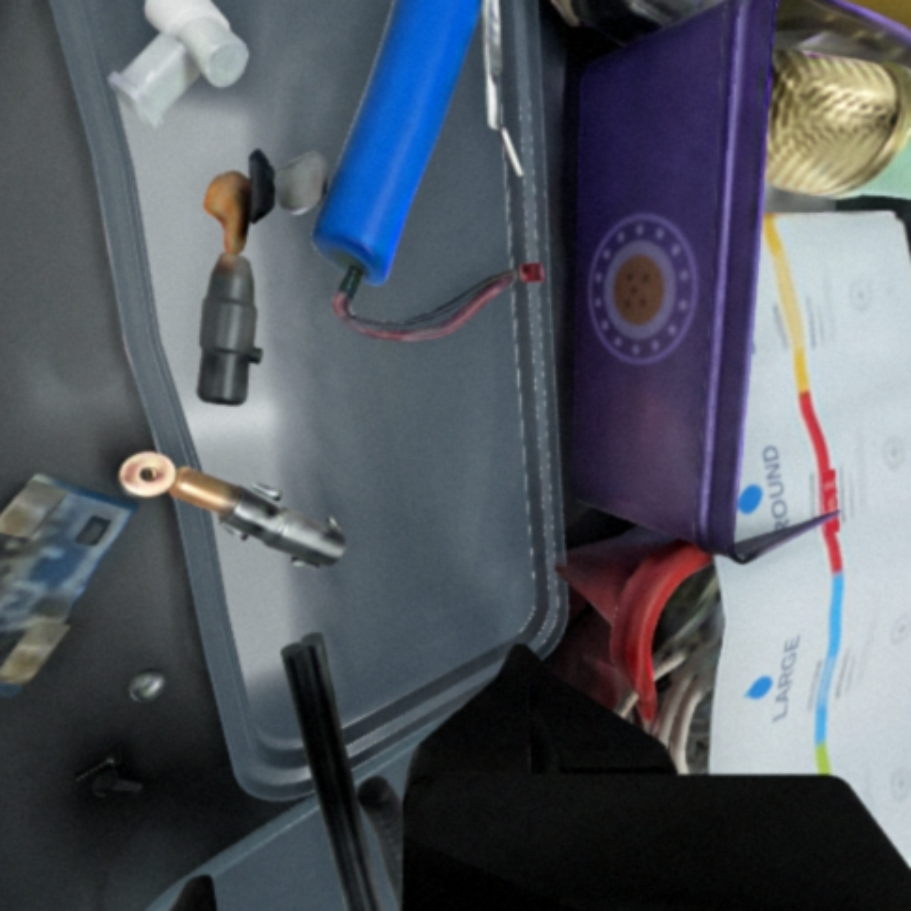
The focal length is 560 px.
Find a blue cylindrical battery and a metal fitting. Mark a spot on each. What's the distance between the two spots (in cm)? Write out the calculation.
Blue cylindrical battery: at (405, 74), depth ≈ 11.2 cm
Metal fitting: at (258, 516), depth ≈ 11.3 cm
Gap in the image plane ≈ 9.4 cm
Depth gap = 11.3 − 11.2 = 0.1 cm
Distance = √(gap in the image plane² + depth gap²) = √(9.4² + 0.1²) = 9.4 cm
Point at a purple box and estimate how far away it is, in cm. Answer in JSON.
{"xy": [701, 181], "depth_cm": 13.0}
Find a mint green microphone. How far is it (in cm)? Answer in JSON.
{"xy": [891, 134], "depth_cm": 14.6}
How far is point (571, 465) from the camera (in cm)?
18.1
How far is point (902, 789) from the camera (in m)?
0.19
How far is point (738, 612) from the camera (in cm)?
15.0
